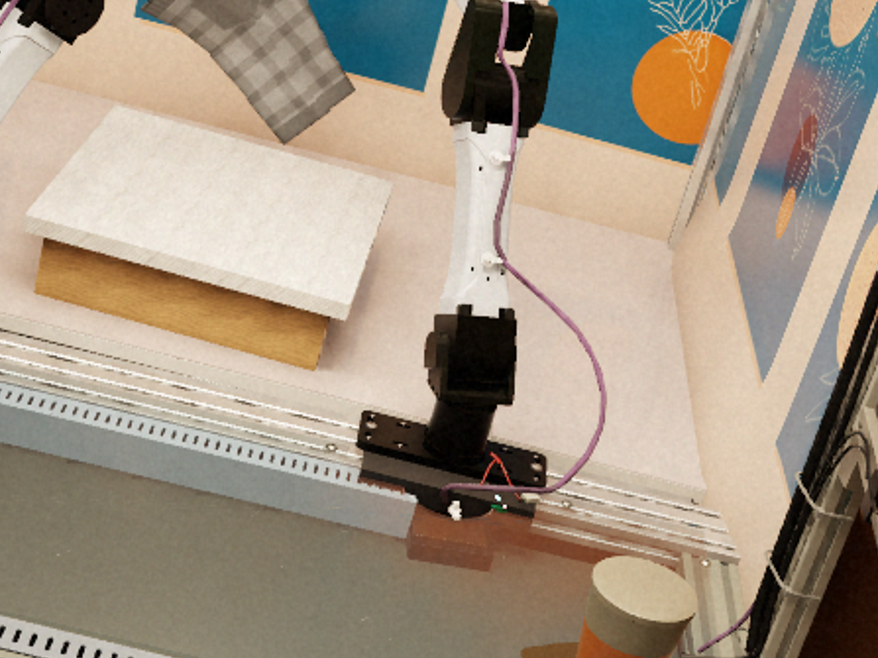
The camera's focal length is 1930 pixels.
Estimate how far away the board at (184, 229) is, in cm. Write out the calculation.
True span ≈ 36.2 cm
Edges: (43, 190), (361, 278)
Apparent span = √((361 − 43)² + (278 − 190)²) = 330 px
Distance from the camera = focal length × true span / apparent span = 1930 × 36.2 / 330 = 211.7 cm
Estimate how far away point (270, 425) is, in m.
1.994
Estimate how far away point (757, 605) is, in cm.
177.2
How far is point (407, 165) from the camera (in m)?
2.709
